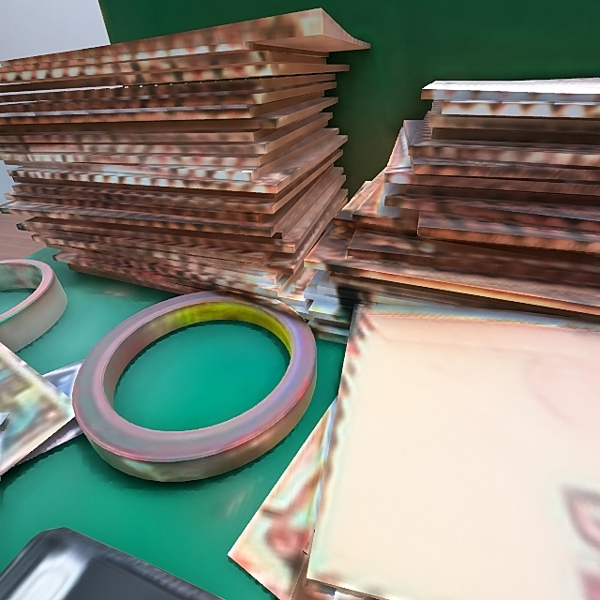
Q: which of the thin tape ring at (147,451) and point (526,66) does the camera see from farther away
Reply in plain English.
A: Ranking the thin tape ring at (147,451) and point (526,66) by depth, the farther comes out as point (526,66).
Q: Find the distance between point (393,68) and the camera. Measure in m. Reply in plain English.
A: The distance between the lens and point (393,68) is 0.233 metres.
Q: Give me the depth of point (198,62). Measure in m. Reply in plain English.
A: In this image, the depth of point (198,62) is roughly 0.150 metres.
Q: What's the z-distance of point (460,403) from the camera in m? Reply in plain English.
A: The camera sees point (460,403) at a depth of 0.112 metres.
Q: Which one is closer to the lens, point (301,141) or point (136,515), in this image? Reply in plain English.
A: Of point (301,141) and point (136,515), the one in front from the camera's view is point (136,515).
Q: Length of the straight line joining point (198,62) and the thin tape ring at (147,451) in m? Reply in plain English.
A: A straight line from point (198,62) to the thin tape ring at (147,451) would be 0.157 metres long.
